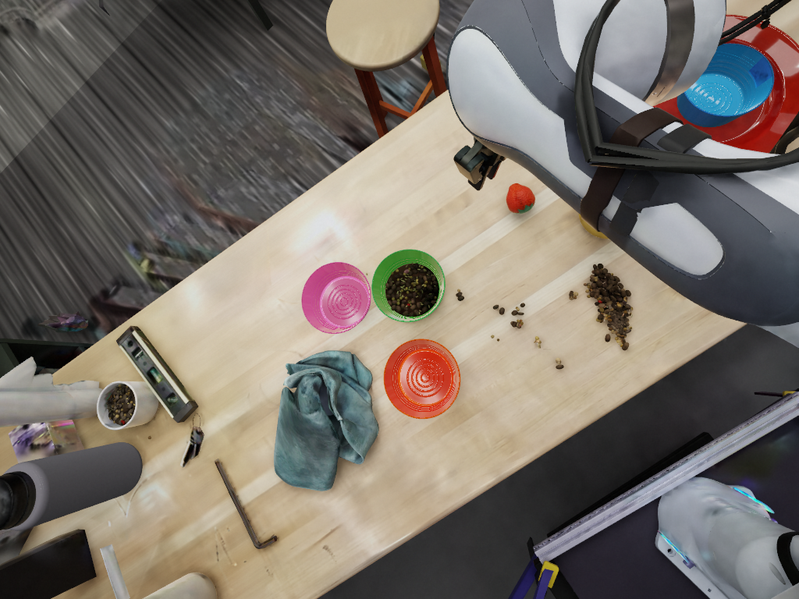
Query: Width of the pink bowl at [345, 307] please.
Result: Roughly 11.6 cm.
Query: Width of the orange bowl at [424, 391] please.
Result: Roughly 11.7 cm.
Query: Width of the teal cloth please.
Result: Roughly 16.5 cm.
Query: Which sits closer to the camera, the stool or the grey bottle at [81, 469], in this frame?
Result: The grey bottle is in front.
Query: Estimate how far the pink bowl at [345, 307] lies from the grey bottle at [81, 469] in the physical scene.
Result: About 46.9 cm, straight-line.
